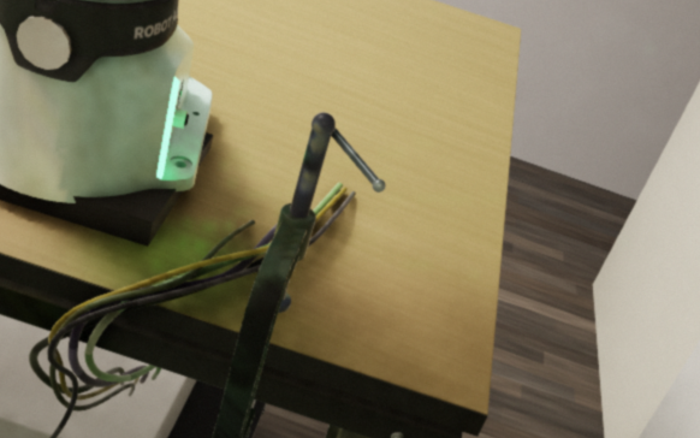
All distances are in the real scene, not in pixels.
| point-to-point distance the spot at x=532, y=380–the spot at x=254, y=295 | 1.5 m |
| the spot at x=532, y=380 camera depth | 1.9 m |
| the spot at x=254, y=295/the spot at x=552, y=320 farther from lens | the spot at x=552, y=320 |
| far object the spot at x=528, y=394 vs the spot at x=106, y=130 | the spot at x=528, y=394 |
